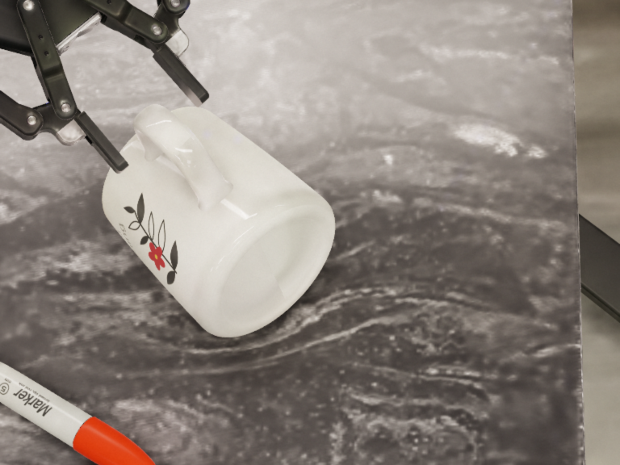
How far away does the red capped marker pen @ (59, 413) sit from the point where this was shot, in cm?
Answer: 95.9 cm
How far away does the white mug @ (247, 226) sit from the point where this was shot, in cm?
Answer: 89.6 cm
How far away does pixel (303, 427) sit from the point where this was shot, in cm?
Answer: 94.8 cm
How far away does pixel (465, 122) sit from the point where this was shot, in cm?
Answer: 101.6 cm
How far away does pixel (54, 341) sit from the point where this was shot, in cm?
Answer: 99.9 cm
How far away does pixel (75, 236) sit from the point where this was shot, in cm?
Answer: 102.8 cm
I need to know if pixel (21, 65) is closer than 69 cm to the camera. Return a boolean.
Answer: False
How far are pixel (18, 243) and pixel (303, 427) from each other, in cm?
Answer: 22.3 cm
